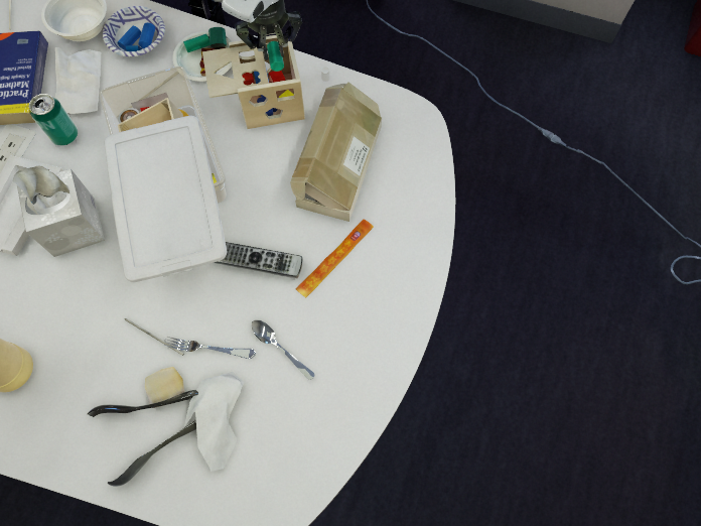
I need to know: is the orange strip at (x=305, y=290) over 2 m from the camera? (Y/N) N
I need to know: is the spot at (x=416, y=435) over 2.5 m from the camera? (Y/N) N
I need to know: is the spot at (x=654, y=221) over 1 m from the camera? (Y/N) Y
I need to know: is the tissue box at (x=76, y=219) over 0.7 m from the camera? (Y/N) Y
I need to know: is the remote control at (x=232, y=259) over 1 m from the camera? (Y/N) Y
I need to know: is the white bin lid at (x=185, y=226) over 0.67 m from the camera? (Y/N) Y
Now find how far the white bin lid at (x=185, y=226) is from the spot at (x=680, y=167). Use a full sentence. The spot at (x=680, y=167) and the white bin lid at (x=185, y=226) are 1.89 m apart.
